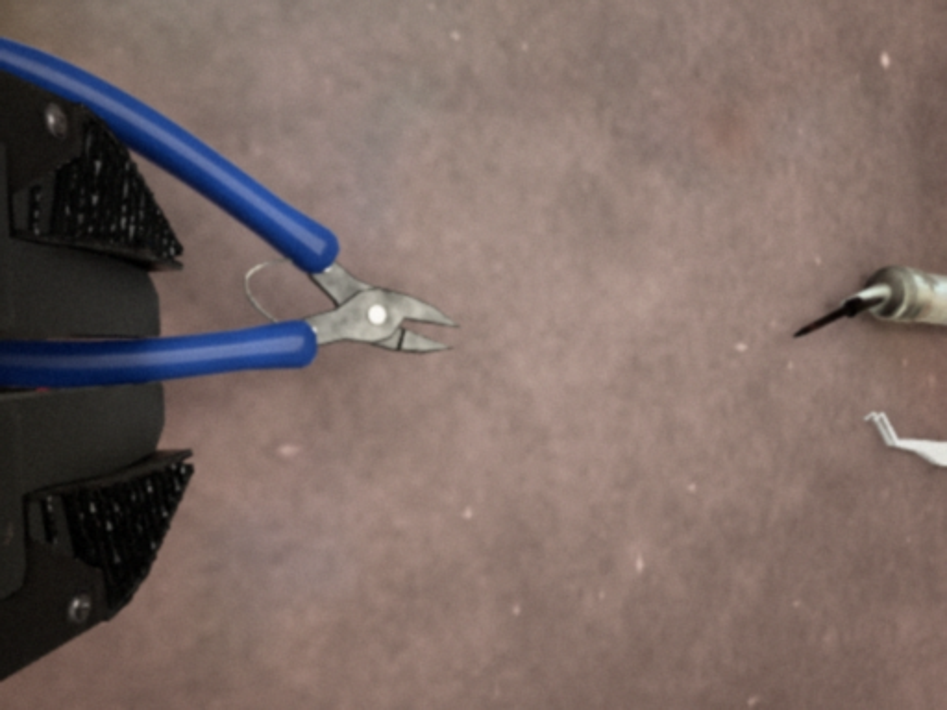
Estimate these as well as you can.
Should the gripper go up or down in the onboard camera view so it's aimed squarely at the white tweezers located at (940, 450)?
down

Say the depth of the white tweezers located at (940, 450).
~378 millimeters

